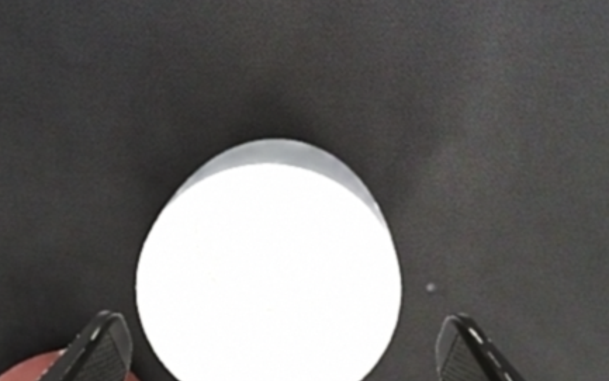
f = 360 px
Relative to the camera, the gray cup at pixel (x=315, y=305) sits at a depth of 18.2 centimeters.
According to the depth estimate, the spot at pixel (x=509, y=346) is 20.7 centimeters from the camera.
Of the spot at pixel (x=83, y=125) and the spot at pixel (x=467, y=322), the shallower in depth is the spot at pixel (x=467, y=322).
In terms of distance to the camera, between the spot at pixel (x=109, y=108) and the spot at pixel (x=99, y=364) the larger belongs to the spot at pixel (x=109, y=108).
